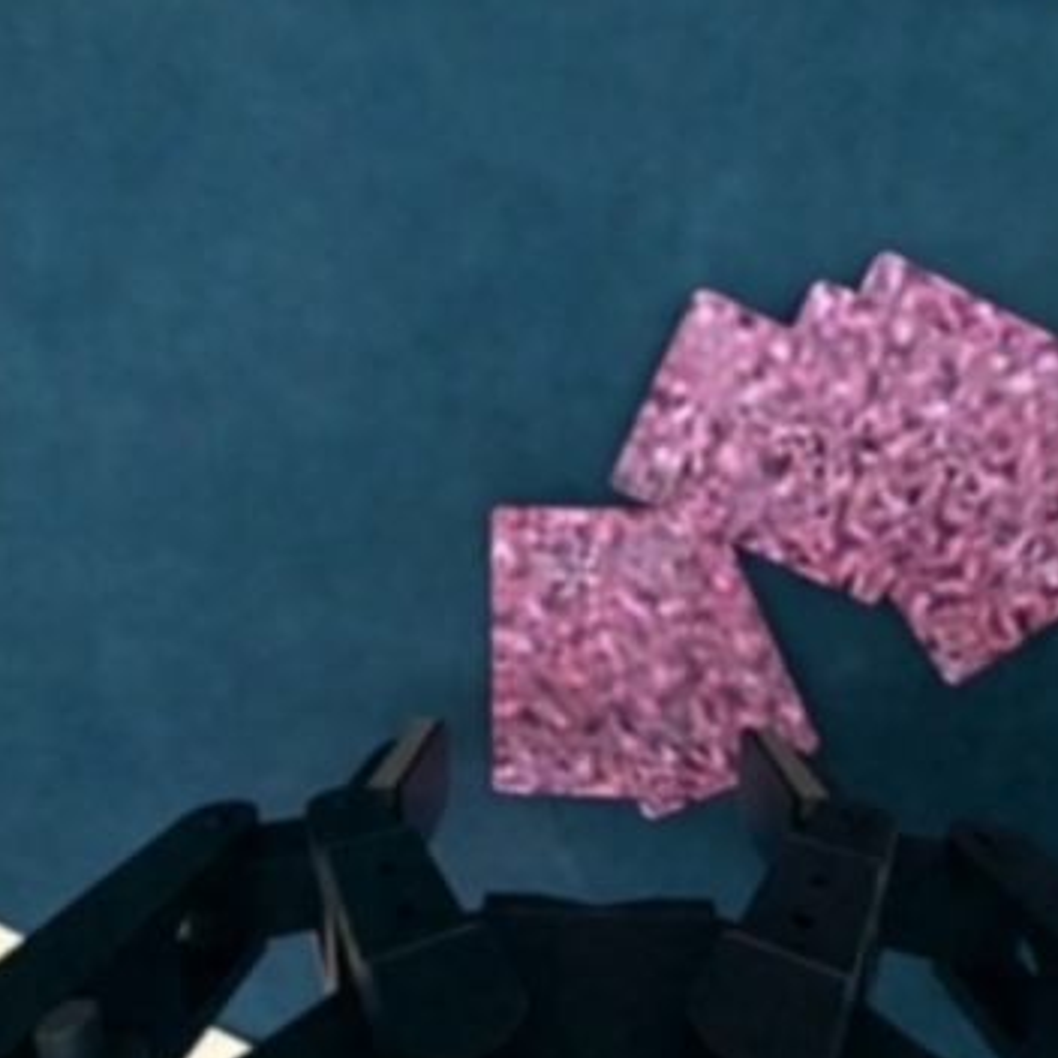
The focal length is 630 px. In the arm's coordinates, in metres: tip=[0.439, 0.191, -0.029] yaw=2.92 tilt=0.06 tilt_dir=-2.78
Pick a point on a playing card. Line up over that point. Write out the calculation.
Playing card: at (581, 659)
Going straight down, the gripper lands at: (585, 709)
Gap right in the picture ≈ -0.002 m
Gap up in the picture ≈ 0.016 m
Picture right, in the arm's axes = (cos(yaw), sin(yaw)) = (cos(2.92), sin(2.92)) = (-0.976, 0.220)
Picture up, in the arm's axes = (-sin(yaw), cos(yaw)) = (-0.220, -0.976)
Move = gap right × picture right + gap up × picture up = -0.002 × (-0.976, 0.220) + 0.016 × (-0.220, -0.976) = (-0.002, -0.016) m
New position = tip + move = (0.439, 0.191) + (-0.002, -0.016) = (0.437, 0.175) m
Length of the move = √((-0.002)² + (-0.016)²) = 0.016 m
Already lined up (within 0.02 m)? 0.016 < 0.02, so yes
